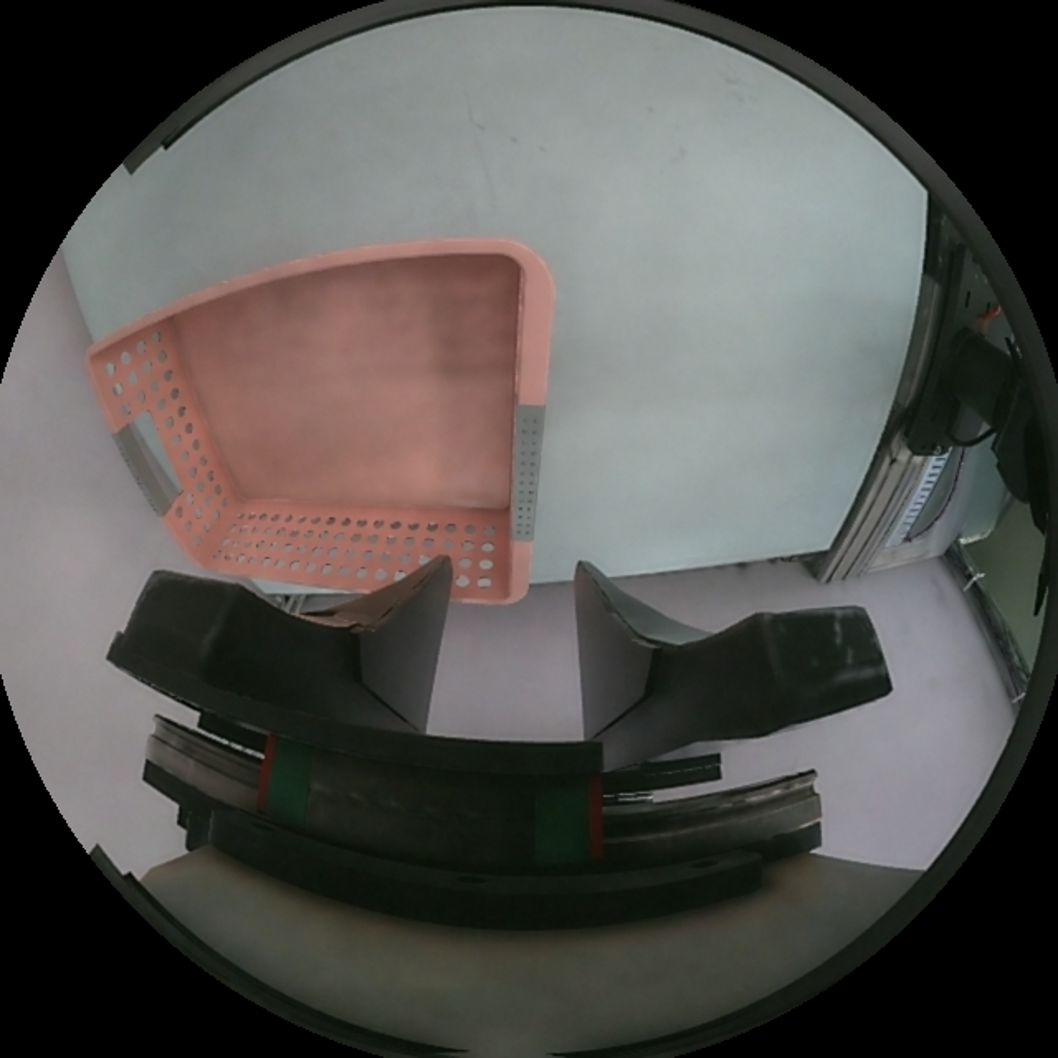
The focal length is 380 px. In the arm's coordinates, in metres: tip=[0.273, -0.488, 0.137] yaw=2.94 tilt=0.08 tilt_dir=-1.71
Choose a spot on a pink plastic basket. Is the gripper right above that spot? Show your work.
Pink plastic basket: at (313, 384)
Going straight down, the gripper lands at: (519, 482)
Gap right in the picture: about -0.147 m
Gap up in the picture: about 0.019 m
Picture right, in the arm's axes = (cos(yaw), sin(yaw)) = (cos(2.94), sin(2.94)) = (-0.980, 0.200)
Picture up, in the arm's axes = (-sin(yaw), cos(yaw)) = (-0.200, -0.980)
Move = gap right * picture right + gap up * picture up = -0.147 * (-0.980, 0.200) + 0.019 * (-0.200, -0.980) = (0.140, -0.048) m
New position = tip + move = (0.273, -0.488) + (0.140, -0.048) = (0.413, -0.536) m
Distance to move = sqrt(0.140^2 + (-0.048)^2) = 0.148 m
Lined up (within 0.02 m)? 0.148 >= 0.02, so no
